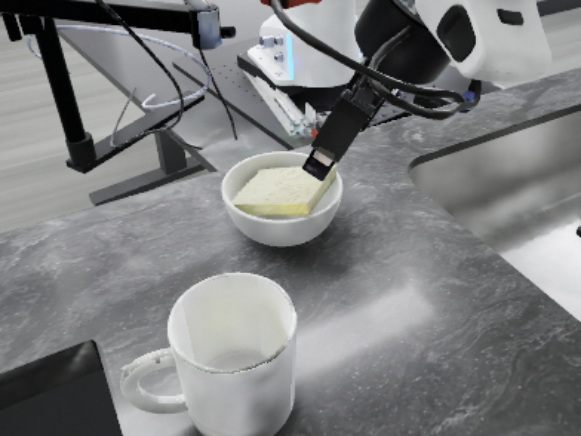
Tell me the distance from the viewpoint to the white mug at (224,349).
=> Close to 41.8 cm.
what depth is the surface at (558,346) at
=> It's roughly 43.6 cm from the lens.
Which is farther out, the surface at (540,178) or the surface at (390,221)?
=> The surface at (540,178) is the farther one.
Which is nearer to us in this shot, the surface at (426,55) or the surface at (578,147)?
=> Looks like the surface at (426,55).
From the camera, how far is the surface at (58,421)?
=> About 62.7 cm from the camera.
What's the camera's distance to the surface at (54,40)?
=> It's 68.5 cm away.
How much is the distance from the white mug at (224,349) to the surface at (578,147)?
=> Just about 66.2 cm.
